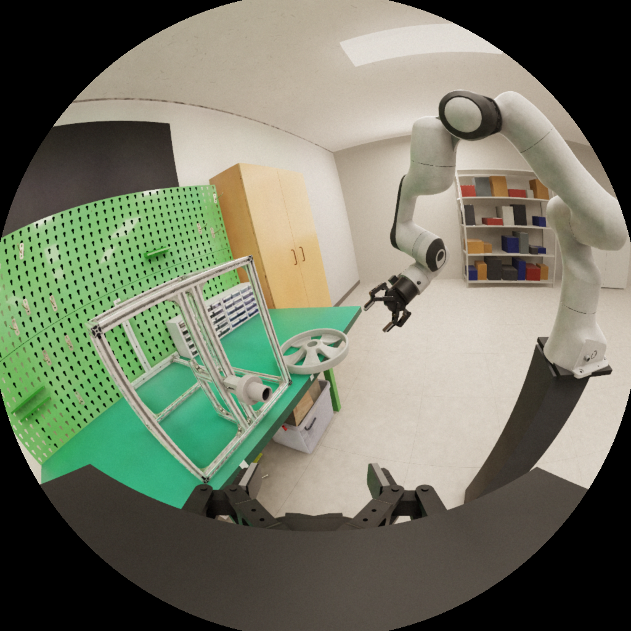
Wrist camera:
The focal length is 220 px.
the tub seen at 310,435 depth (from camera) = 1253 millimeters
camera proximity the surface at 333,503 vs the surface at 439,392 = the surface at 333,503
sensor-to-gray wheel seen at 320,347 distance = 848 millimeters
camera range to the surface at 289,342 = 971 millimeters
